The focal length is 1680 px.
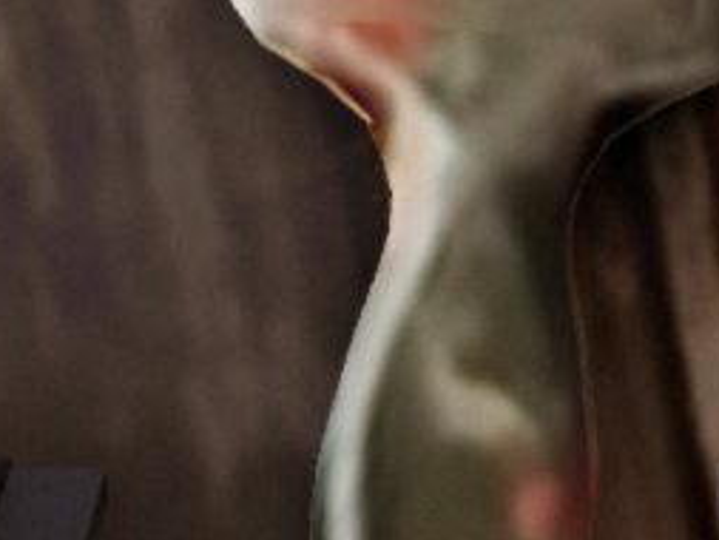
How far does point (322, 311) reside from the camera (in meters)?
0.155

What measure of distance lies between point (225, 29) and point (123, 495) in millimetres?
44

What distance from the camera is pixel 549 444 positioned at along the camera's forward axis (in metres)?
0.142

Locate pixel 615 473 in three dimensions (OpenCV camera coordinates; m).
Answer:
(0.024, 0.019, 0.155)

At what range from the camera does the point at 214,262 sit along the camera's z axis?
0.155m

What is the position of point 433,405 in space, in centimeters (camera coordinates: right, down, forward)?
(0.6, 1.1, 14.2)

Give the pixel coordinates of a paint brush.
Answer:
[501, 24]

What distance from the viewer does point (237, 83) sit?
0.508 feet

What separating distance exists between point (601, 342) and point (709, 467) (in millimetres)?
15

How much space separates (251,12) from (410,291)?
2.7 cm

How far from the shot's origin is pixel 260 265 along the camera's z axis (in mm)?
155

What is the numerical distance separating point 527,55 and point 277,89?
0.026 metres

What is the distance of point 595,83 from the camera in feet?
0.459

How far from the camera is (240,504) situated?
0.156m

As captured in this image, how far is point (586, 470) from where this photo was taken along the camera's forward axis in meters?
0.144
